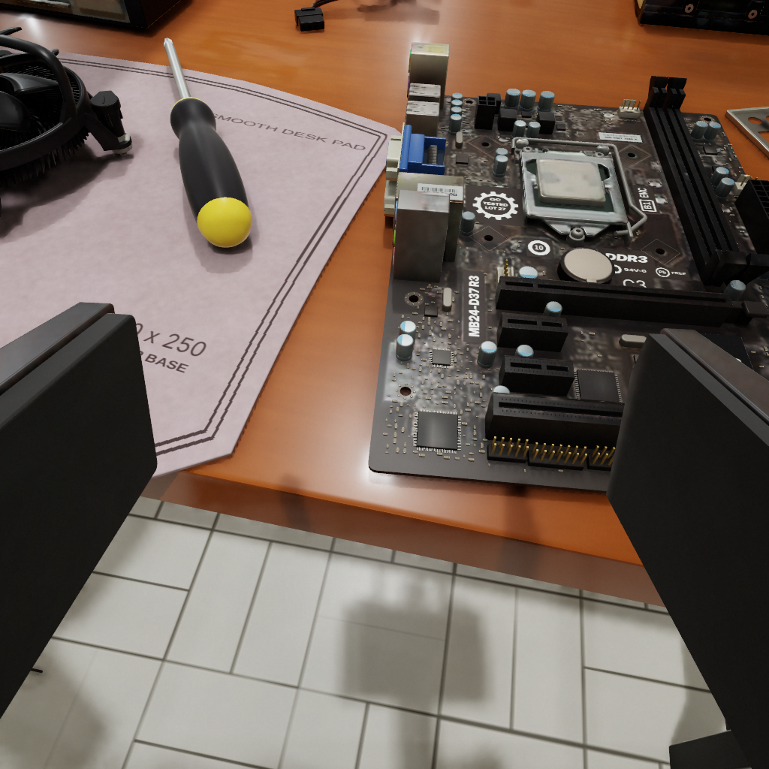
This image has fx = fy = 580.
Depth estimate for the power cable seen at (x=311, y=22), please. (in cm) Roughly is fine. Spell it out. thirty-eight centimetres
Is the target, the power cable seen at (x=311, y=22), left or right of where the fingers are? left
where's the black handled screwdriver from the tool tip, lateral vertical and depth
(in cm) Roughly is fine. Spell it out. left: eight centimetres, then up: one centimetre, then forward: twenty centimetres
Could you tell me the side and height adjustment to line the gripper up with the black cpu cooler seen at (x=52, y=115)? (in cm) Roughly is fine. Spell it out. left: fifteen centimetres, then up: three centimetres
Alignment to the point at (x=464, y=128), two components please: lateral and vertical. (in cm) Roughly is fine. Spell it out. right: four centimetres, then up: two centimetres
